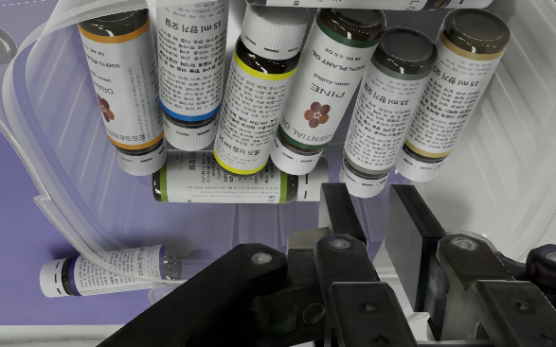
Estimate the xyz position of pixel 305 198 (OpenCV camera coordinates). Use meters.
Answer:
(0.012, 0.011, 0.249)

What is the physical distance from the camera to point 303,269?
0.125 m

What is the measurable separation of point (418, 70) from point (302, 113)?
4.5 cm

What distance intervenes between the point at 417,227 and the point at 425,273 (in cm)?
1.2

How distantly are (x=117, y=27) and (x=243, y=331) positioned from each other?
0.106 m

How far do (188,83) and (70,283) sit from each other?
171 mm

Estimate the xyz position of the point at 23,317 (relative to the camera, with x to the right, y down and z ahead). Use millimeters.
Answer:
(-180, 102, 386)

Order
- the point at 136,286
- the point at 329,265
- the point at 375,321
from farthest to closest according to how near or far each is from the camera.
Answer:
the point at 136,286 → the point at 329,265 → the point at 375,321

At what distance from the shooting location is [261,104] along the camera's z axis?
201 mm

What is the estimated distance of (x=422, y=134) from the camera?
0.733 ft

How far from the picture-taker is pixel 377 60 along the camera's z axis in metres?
0.197

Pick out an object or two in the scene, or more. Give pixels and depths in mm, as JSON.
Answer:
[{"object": "vial", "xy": [274, 41], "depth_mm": 181}]

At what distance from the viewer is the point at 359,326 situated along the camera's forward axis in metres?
0.090

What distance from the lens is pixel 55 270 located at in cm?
31.1

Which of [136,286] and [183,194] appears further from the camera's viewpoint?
[136,286]

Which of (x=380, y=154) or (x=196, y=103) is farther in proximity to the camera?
(x=380, y=154)

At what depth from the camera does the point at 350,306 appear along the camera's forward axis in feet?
0.312

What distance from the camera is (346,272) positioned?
0.370 feet
